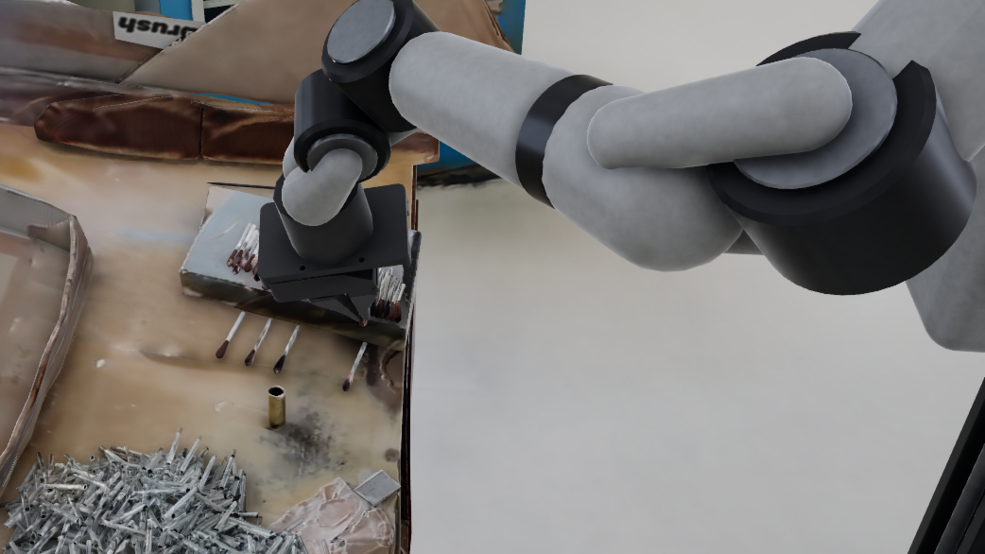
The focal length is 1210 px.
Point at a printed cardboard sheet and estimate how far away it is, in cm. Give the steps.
Position in the image: (43, 24)
Endpoints: (72, 76), (78, 4)
Apparent size = √((78 - 72)² + (76 - 4)²) = 72 px
Physical size ≈ 6.9 cm
Depth = focal length × physical size / apparent size = 1210 × 6.9 / 72 = 116.0 cm
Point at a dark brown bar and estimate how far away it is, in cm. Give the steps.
Position in the image: (252, 135)
Endpoints: (239, 162), (243, 103)
Apparent size = √((243 - 239)² + (162 - 103)²) = 59 px
Physical size ≈ 5.6 cm
Depth = focal length × physical size / apparent size = 1210 × 5.6 / 59 = 114.8 cm
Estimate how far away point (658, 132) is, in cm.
47.8
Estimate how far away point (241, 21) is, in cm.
115.1
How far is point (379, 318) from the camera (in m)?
0.943
